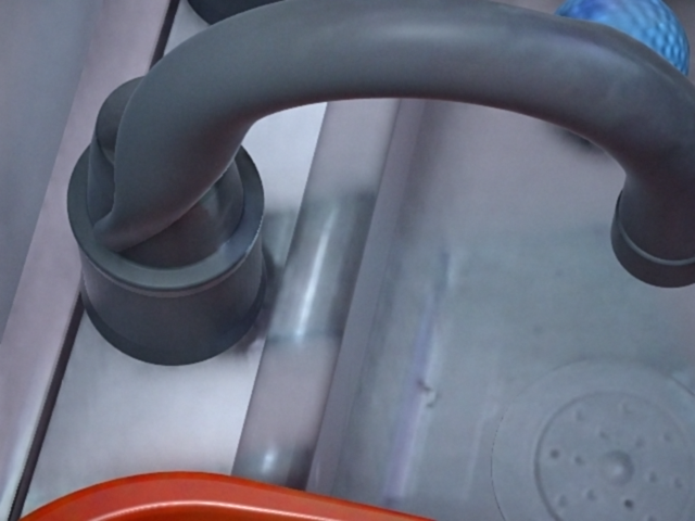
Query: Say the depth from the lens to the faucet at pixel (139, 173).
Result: 16.9 inches
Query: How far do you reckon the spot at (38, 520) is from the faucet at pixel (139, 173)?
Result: 3.5 inches
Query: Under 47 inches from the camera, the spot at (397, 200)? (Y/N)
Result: Y
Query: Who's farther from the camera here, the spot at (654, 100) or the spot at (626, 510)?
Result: the spot at (626, 510)
